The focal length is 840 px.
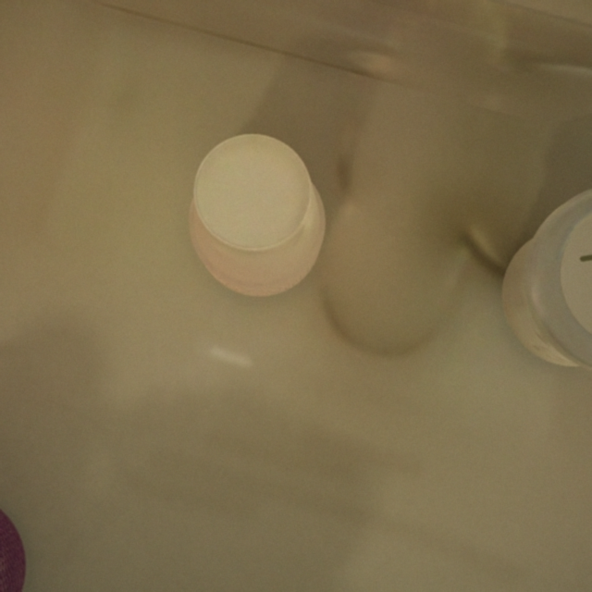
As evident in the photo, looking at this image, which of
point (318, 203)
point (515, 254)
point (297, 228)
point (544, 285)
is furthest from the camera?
point (515, 254)

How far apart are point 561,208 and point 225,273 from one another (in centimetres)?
16.4

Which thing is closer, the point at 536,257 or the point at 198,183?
the point at 198,183

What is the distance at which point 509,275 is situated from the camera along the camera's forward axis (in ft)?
1.506

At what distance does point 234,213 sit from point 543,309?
0.146m

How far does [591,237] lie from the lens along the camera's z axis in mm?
385

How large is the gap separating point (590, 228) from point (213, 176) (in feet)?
0.566

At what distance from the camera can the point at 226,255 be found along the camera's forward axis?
38.2 centimetres

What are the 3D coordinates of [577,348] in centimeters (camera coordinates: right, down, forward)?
(12.7, 2.4, 38.1)

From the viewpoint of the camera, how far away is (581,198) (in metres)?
0.387

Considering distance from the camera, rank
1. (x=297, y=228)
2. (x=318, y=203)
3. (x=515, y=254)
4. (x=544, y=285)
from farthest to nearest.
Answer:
(x=515, y=254) > (x=318, y=203) > (x=544, y=285) > (x=297, y=228)

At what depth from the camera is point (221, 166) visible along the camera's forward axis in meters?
0.361

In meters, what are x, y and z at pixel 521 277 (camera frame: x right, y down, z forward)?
(0.114, -0.010, 0.426)

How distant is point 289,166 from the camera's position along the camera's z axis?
14.24 inches

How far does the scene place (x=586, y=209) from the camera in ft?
1.269

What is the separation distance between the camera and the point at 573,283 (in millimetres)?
382

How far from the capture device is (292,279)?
435mm

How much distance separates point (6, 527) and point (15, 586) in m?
0.032

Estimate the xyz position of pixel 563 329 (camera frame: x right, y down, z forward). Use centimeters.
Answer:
(12.1, 1.5, 38.2)

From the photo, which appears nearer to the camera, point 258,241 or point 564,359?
point 258,241

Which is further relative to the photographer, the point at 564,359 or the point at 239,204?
the point at 564,359

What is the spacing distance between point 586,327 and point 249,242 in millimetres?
157
